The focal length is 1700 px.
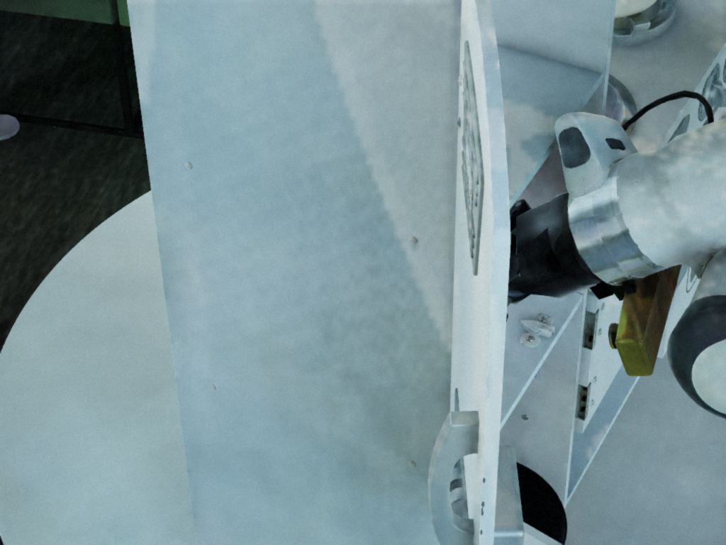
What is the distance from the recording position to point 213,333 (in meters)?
1.41

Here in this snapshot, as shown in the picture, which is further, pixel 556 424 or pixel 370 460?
pixel 556 424

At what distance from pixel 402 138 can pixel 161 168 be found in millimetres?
233

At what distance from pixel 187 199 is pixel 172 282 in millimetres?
100

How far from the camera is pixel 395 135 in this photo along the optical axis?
1.17m

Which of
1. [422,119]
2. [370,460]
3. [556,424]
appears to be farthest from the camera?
[556,424]

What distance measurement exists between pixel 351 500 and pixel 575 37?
0.44m

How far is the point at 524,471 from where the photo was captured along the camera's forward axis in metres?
1.67

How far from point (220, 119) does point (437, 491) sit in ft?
1.17

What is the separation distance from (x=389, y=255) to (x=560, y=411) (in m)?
0.45

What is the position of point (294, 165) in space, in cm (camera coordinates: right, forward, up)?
(-5.0, 124.0, 7.8)

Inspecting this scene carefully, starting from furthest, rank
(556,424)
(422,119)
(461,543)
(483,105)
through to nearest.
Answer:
(556,424), (422,119), (461,543), (483,105)

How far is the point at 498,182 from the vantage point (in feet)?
2.87

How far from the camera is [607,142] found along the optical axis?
1.26 metres

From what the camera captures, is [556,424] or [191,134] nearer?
[191,134]

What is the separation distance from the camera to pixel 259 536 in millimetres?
1566

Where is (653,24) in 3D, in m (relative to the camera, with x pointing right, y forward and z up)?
(0.286, 1.675, 0.244)

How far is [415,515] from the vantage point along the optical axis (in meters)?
1.43

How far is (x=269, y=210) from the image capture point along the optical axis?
50.50 inches

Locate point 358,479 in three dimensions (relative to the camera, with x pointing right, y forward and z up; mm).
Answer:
(-4, 1438, -175)

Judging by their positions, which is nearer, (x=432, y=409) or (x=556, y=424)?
(x=432, y=409)

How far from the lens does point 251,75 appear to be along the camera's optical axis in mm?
1204

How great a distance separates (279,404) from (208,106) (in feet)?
0.98
